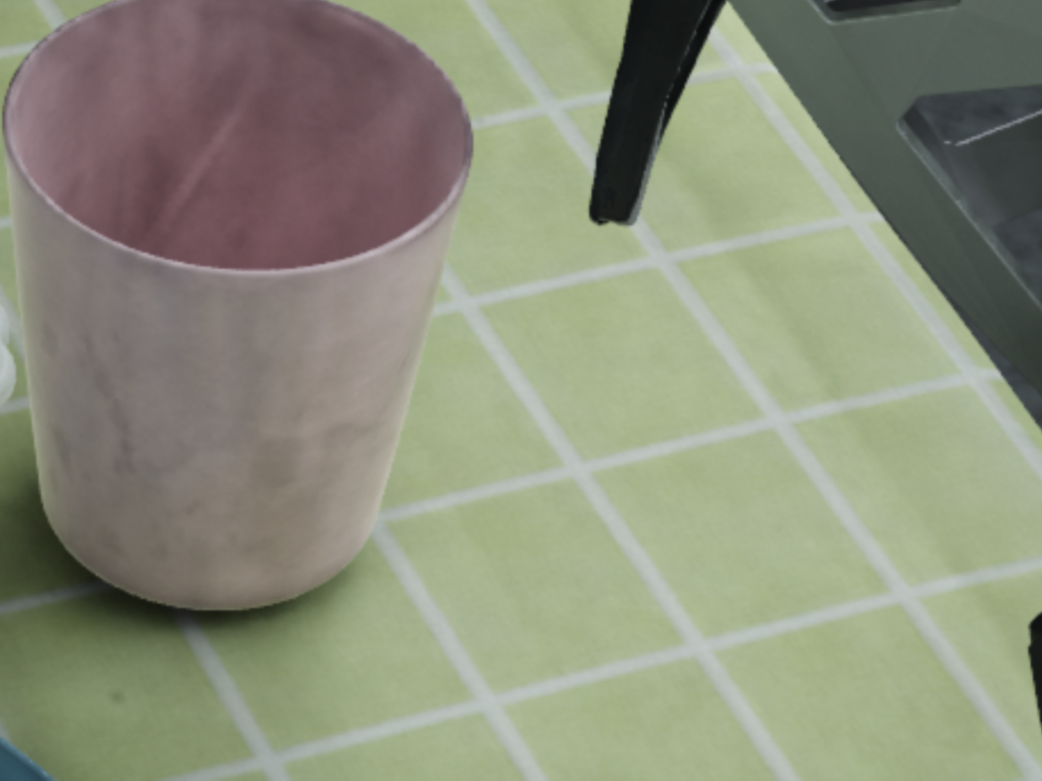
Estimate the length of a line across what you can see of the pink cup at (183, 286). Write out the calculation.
Real size ≈ 6.8 cm
Edges: (14, 244), (422, 346)
Apparent size = √((422 - 14)² + (346 - 244)²) = 421 px
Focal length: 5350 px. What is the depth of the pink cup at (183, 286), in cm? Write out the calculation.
Depth = focal length · real size / apparent size = 5350 · 6.8 / 421 = 86.4 cm
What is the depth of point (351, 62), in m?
0.887
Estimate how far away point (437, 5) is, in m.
1.026
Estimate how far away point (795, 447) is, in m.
0.936
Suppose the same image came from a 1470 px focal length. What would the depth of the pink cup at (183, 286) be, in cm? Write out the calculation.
Depth = focal length · real size / apparent size = 1470 · 6.8 / 421 = 23.7 cm
